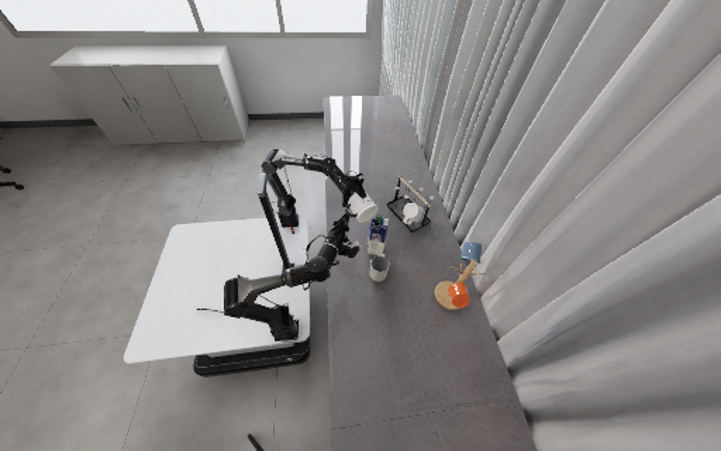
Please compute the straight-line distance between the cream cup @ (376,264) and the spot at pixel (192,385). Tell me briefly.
Best guess: 56.5 inches.

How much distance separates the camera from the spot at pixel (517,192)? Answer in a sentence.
Its depth is about 37.1 inches.

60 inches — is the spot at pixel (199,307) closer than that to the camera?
Yes.

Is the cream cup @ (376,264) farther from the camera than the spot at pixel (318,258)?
Yes.

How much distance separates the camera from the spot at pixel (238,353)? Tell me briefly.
About 62.4 inches.

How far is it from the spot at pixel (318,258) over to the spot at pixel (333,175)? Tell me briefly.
Roughly 15.6 inches.

